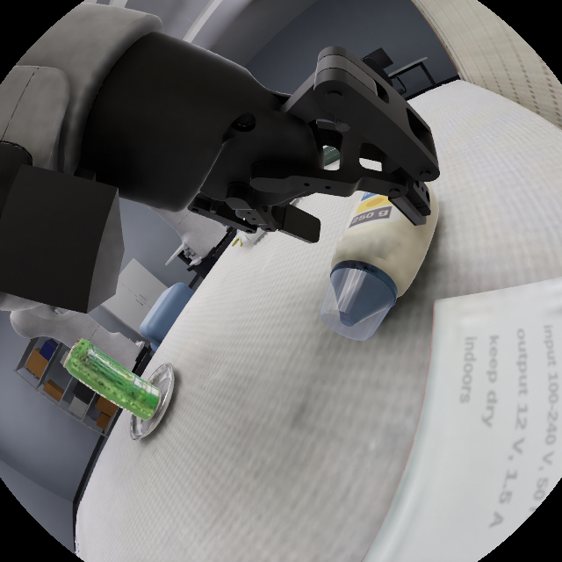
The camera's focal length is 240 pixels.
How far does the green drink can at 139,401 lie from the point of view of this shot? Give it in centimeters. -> That's 25.2 centimeters.
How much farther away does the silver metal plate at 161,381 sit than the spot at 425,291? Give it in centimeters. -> 19.8 centimeters, approximately.
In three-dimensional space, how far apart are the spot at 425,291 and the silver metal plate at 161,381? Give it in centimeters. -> I get 38.2 centimeters.
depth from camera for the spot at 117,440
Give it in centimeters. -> Estimated at 30.2 centimeters.
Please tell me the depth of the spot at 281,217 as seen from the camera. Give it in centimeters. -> 17.1 centimeters or so.
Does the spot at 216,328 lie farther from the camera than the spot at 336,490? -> yep
